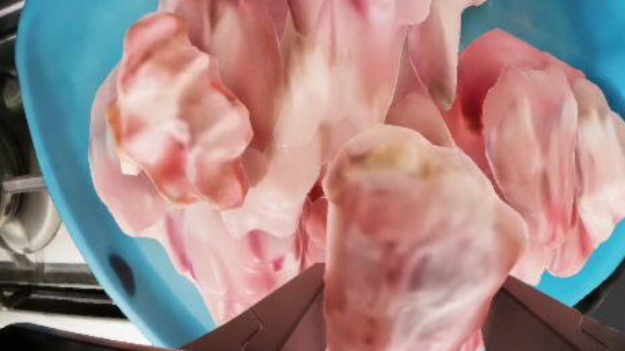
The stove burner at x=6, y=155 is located 0.245 m from the end effector's fingertips.
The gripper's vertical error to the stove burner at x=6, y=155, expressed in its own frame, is 0.019 m up.
